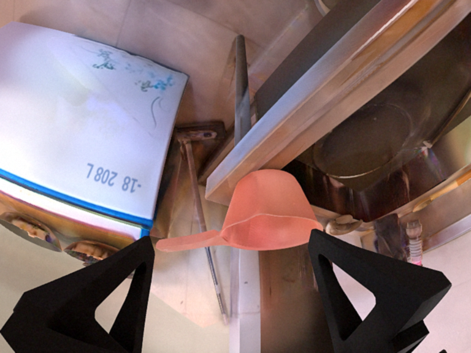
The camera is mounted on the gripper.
* **tool tip to the spot at pixel (236, 209) along axis:** 0.15 m
* **finger alignment to the tap at (414, 252):** right by 0.38 m; down by 0.19 m
* **the pink plastic water ladle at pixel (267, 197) separation from fingertips:** 0.16 m
* **gripper-frame up/down to the spot at pixel (328, 38):** up by 0.18 m
* **end effector to the tap at (414, 252) axial:** 0.11 m
* **the spot at pixel (275, 81) above/below tool axis (wrist cam):** up by 0.10 m
* **left or right from the fingertips to the spot at pixel (328, 38):** right
* **the spot at pixel (236, 209) left/right of gripper:** right
